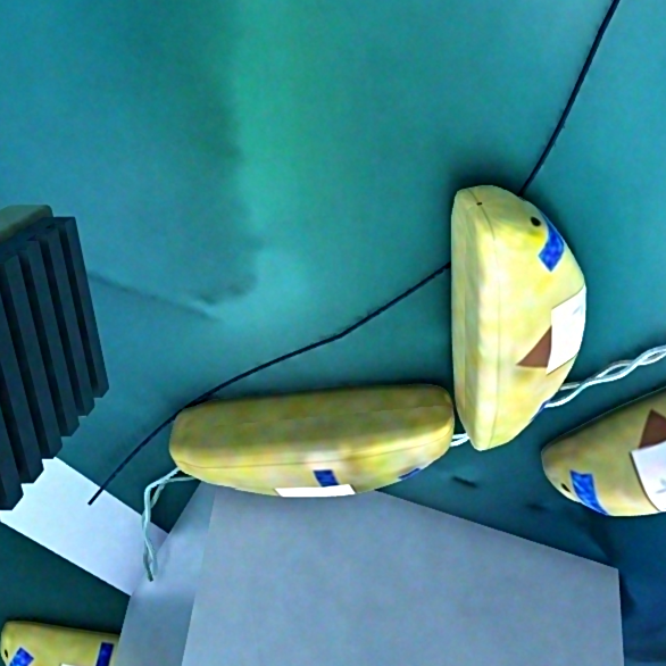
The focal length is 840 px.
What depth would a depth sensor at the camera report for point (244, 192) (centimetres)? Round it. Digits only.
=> 23
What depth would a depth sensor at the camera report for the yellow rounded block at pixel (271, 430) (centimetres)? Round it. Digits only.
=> 27
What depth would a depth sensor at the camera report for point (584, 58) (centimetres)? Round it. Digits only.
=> 20
